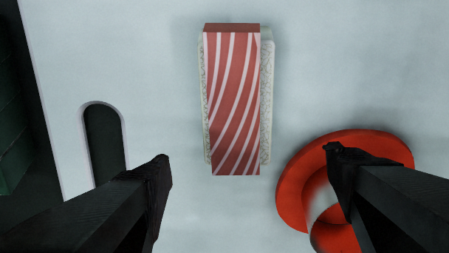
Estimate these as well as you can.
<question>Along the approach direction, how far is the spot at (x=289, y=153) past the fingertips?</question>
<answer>7.5 centimeters</answer>
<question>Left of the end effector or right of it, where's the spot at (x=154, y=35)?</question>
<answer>Left</answer>
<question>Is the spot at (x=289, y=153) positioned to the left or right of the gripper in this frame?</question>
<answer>Right</answer>
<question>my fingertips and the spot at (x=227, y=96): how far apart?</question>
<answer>4.1 centimeters</answer>
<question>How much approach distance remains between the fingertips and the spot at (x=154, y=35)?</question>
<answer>7.6 centimeters</answer>
